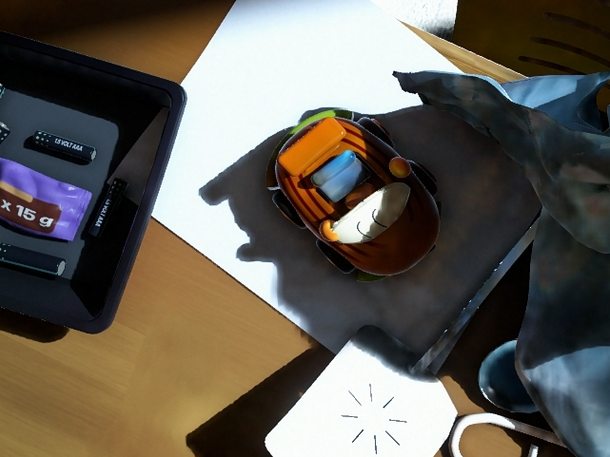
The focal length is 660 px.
The estimated depth of the white clothes hanger at (x=458, y=427) from the camera is 45 cm.
The actual distance between the slotted rectangular slab at (x=316, y=427) and the orange toy car at (x=361, y=191) is close to 15 cm.
Looking through the camera, the orange toy car at (x=361, y=191) is about 42 cm away.
The camera is separated from the sweet at (x=64, y=210) by 47 cm.
distance from the sweet at (x=64, y=210) to the white clothes hanger at (x=458, y=427) is roughly 31 cm
From point (x=596, y=418) to point (x=194, y=116) it is 34 cm.
From the viewpoint of this photo, point (x=194, y=116) is 48 cm away.
